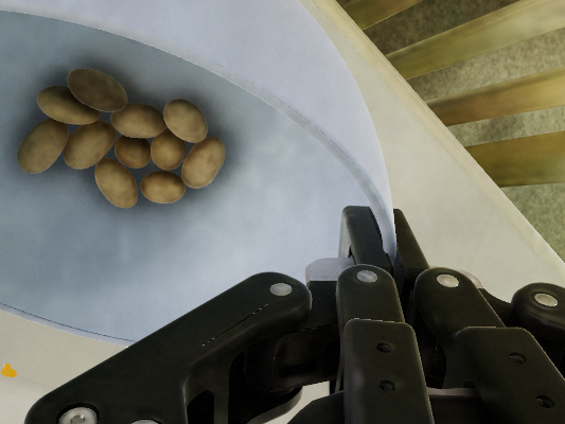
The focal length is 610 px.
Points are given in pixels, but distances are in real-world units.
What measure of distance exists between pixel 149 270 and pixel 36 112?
0.227 feet

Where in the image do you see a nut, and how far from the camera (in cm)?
(95, 94), 19.7 cm

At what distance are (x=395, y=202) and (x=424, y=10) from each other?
93.9cm

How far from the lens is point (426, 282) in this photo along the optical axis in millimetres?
125

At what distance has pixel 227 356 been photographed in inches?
4.14

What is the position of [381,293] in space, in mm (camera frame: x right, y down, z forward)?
(19, 16, 120)

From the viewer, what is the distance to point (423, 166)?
37.9 centimetres

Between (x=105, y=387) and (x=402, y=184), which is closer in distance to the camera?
(x=105, y=387)

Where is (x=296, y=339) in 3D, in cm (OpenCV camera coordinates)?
(0.3, 2.5, 11.9)

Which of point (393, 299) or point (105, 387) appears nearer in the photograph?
point (105, 387)

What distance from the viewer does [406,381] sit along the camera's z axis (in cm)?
9.0

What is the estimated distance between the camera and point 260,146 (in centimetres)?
21.7

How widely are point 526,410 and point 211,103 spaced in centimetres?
15.1

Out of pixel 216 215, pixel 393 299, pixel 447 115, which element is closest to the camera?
pixel 393 299

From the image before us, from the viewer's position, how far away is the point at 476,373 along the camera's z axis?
98 millimetres

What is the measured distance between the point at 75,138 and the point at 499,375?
16.5 centimetres

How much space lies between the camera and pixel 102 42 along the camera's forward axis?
0.193m

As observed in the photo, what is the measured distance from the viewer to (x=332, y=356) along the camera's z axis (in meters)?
0.125
